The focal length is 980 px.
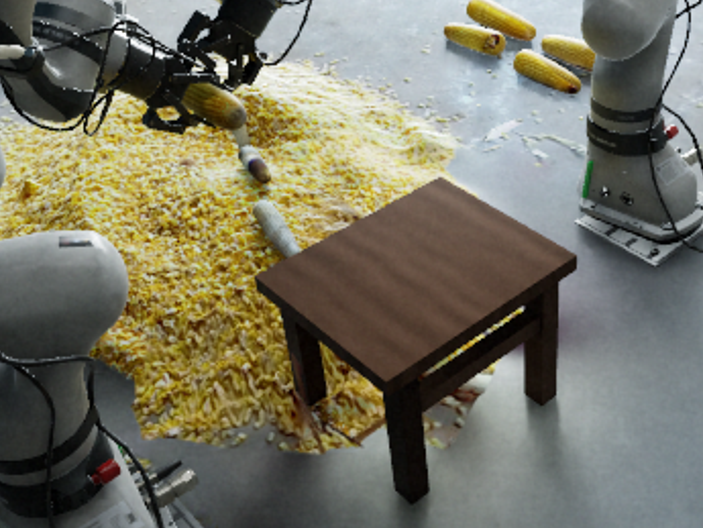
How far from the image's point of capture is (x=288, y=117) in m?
1.77

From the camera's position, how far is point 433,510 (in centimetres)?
116.1

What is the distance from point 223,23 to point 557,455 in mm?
821

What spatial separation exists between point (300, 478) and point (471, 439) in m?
0.22

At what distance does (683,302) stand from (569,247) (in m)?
0.21

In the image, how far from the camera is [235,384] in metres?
1.34

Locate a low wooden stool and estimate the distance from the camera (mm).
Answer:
[380,304], 1109 mm

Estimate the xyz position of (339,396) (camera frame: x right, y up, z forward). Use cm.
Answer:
(-1.3, -17.3, 130.6)

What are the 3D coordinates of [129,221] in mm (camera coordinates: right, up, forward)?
(-344, 69, 1600)

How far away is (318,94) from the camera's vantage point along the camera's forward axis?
1.90 m

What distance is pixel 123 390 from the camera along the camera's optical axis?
138.3 centimetres

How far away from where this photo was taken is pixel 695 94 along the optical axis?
1.85 m

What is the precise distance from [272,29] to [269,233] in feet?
3.02

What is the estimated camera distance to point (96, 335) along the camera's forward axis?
972 millimetres

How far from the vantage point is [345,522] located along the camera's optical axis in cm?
116.5
